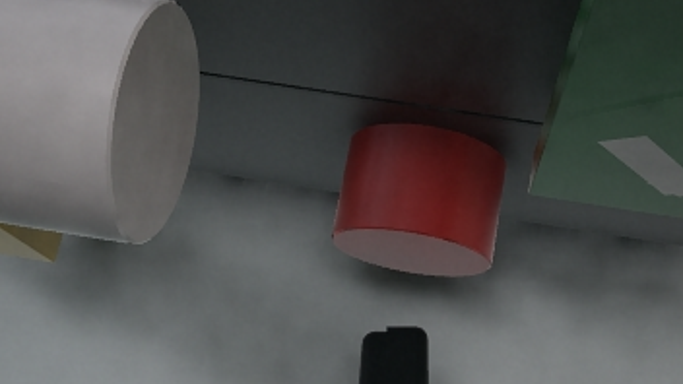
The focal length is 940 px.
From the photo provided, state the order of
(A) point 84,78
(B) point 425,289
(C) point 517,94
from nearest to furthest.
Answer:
(A) point 84,78
(C) point 517,94
(B) point 425,289

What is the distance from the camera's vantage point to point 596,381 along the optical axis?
17.1 centimetres

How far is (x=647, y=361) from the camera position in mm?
171

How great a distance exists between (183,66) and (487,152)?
67 millimetres

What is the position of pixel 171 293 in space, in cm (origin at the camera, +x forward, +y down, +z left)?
(18.3, 2.0, 3.2)

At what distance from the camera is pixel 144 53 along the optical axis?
0.262 feet

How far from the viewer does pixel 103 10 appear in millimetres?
79

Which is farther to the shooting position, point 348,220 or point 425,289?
point 425,289

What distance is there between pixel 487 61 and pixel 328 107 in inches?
1.28

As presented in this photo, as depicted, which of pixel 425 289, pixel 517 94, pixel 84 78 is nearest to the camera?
pixel 84 78

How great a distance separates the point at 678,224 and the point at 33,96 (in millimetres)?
121

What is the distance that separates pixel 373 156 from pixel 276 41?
2.7cm

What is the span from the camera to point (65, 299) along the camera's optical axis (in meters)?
0.185

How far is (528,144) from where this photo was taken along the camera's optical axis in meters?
0.142

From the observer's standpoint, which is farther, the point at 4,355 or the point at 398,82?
the point at 4,355

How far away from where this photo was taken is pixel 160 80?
0.084 meters

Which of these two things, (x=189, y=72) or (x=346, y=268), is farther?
(x=346, y=268)

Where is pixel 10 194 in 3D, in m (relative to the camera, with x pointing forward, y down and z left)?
(0.080, 0.000, 0.027)

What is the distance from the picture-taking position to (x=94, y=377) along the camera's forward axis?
0.589 ft

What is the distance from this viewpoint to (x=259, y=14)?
0.119 m

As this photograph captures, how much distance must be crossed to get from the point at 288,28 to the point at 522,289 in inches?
3.15

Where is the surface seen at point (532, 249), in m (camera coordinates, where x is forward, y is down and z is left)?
(0.180, 0.011, -0.037)
